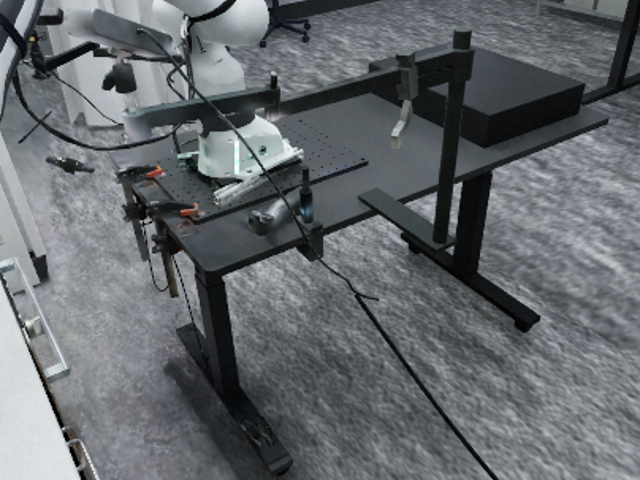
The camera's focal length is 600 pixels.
From the viewpoint of this photo, pixel (509, 73) is 168 centimeters away.
From the viewpoint of this photo, pixel (327, 395) is 182 centimeters away.
From the viewpoint of this photo, the dark grey cylinder near (270, 213) is 121 centimeters away.
From the viewpoint of this photo, the oven door handle near (54, 374) is 113 centimeters away.
